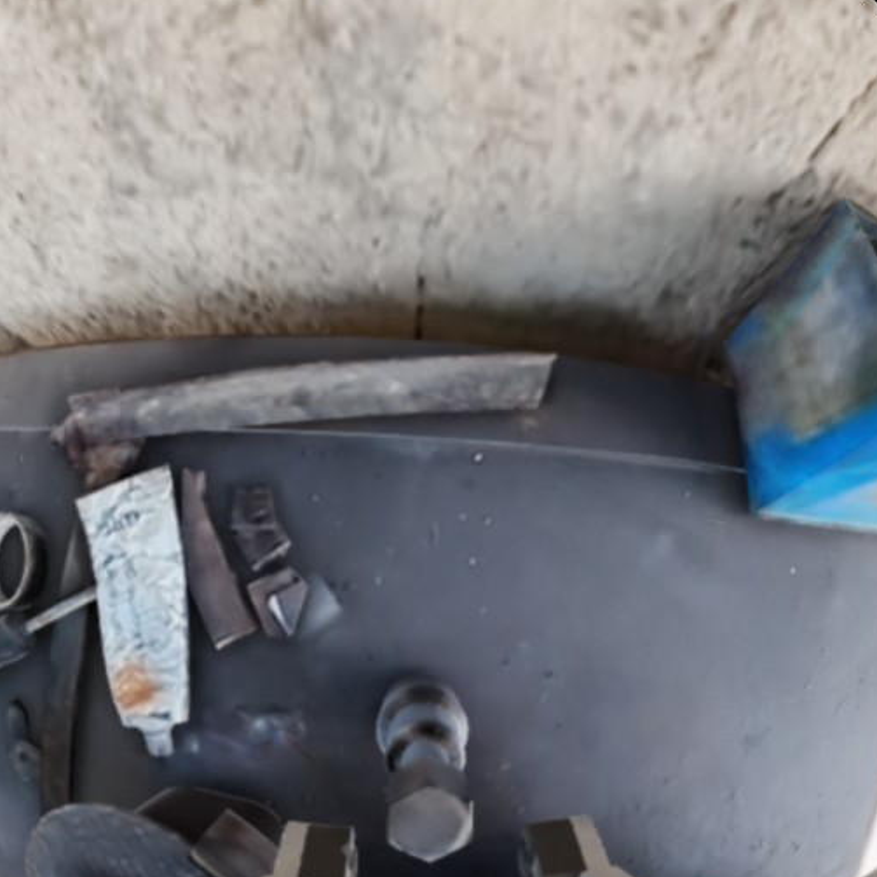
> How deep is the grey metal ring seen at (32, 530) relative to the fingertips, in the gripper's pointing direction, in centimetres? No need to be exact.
Close to 11 centimetres.
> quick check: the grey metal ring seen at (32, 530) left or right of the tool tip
Confirmed: left.
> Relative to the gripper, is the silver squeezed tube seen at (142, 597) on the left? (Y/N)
Y.
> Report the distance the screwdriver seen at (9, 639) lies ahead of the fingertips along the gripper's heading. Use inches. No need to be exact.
I'd say 3 inches.
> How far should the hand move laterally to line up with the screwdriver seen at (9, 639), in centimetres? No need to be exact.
It comes to 21 centimetres to the left.
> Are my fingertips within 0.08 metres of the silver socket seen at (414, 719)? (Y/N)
Y.
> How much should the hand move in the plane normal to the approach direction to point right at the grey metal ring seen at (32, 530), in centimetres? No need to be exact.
Move the gripper 21 centimetres to the left and 4 centimetres up.
